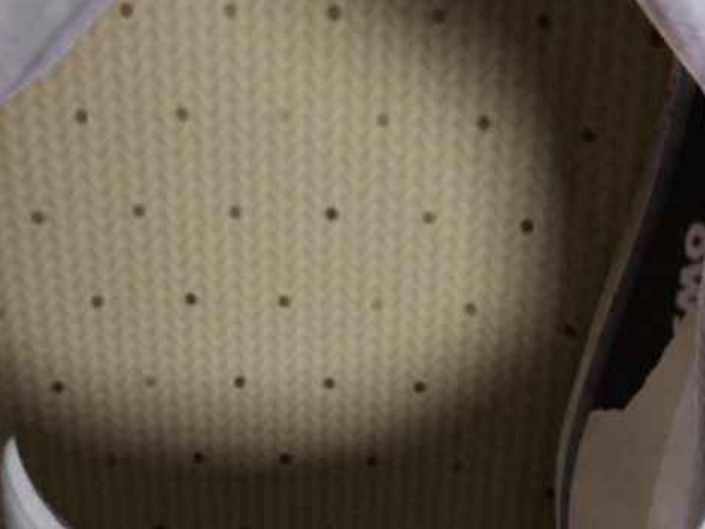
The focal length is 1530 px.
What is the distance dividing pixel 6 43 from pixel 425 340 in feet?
0.365

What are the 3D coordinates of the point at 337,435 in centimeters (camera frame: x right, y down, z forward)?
(-0.2, 2.3, 20.0)

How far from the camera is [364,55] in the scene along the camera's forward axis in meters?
0.173

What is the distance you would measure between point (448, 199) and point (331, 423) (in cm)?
3.7

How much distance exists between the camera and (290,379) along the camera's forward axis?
7.70 inches

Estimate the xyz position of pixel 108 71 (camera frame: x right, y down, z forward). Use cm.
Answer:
(-2.7, -2.2, 17.3)

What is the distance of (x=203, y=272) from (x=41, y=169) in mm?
23

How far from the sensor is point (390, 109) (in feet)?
0.577

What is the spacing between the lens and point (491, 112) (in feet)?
0.575

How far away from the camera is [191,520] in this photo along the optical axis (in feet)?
0.681

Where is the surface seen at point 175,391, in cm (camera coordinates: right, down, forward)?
(-2.3, 1.6, 19.7)

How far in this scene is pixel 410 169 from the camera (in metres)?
0.179

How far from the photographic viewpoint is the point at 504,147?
177mm

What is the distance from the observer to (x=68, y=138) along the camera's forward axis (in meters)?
0.177

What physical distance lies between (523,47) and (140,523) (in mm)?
84

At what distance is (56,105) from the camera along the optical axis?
0.572 ft
